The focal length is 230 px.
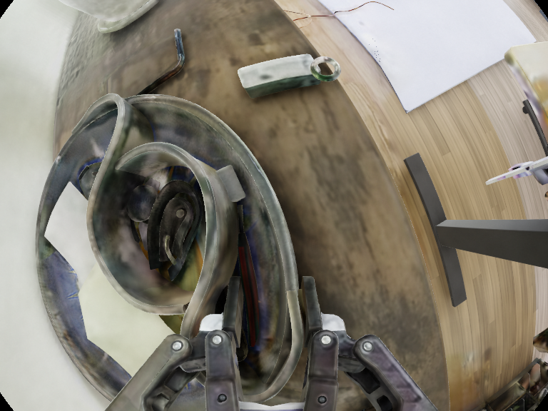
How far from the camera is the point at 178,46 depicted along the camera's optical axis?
0.172 m

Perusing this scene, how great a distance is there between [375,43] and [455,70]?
455mm

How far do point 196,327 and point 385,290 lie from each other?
4.82 inches

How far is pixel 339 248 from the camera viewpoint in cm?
14.2

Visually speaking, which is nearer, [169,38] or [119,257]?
[119,257]

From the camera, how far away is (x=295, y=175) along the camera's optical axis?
150 mm

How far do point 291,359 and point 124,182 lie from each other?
0.158m

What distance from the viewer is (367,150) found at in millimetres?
142

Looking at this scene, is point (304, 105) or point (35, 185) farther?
point (35, 185)

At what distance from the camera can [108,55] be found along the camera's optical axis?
20.8cm

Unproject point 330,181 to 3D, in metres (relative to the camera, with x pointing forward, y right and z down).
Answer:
(0.146, 0.037, -0.016)

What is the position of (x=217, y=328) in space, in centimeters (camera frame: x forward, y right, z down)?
(9.8, -2.7, 6.0)

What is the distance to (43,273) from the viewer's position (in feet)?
0.494

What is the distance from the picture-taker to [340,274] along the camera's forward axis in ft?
0.462

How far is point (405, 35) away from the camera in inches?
32.59

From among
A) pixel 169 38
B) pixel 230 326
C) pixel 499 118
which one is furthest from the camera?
pixel 499 118

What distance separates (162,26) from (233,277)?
28.3 cm
